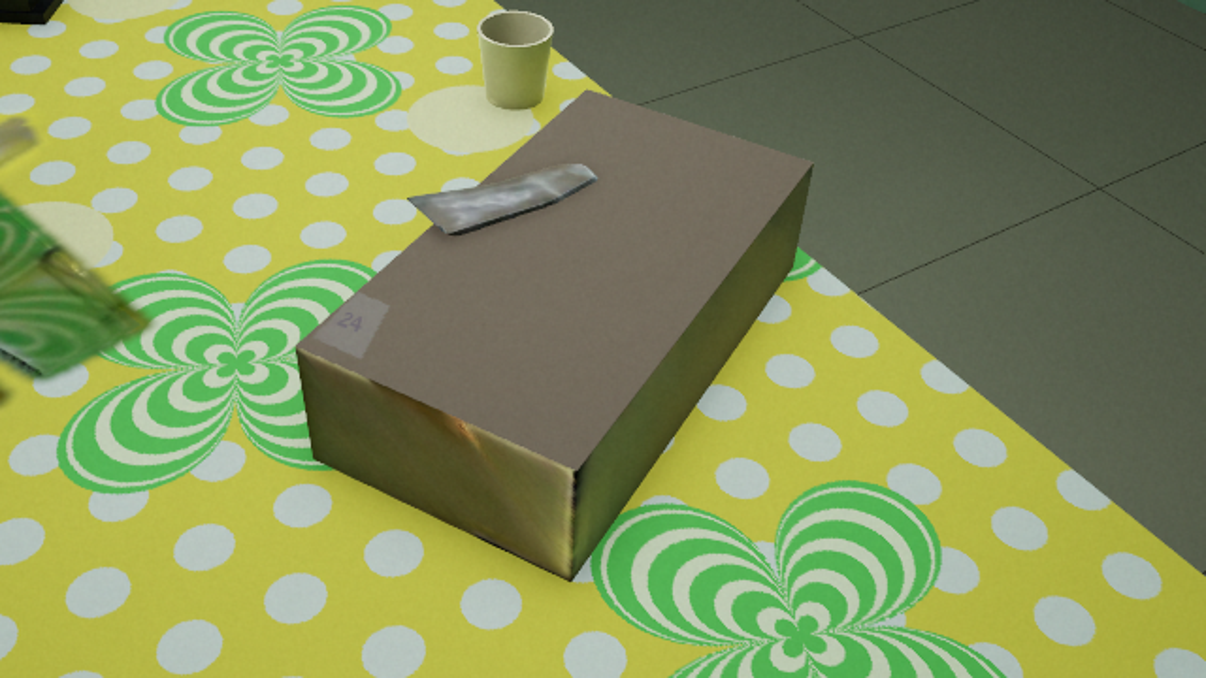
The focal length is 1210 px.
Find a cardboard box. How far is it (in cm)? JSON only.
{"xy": [490, 432], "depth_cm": 49.1}
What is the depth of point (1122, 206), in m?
1.967
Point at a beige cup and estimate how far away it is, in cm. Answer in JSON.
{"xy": [511, 89], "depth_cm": 80.2}
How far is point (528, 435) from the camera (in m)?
0.490
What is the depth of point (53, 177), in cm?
73.1
